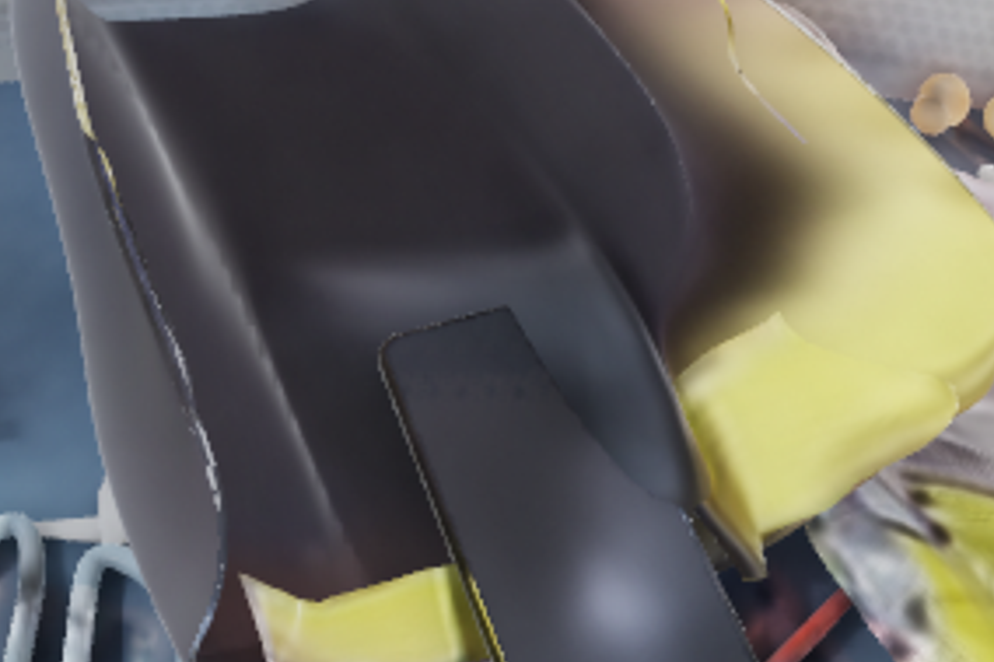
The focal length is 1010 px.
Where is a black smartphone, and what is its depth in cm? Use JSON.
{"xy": [579, 656], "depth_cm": 25.6}
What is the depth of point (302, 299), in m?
0.362
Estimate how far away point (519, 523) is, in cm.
27.7
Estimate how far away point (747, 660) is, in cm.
25.4
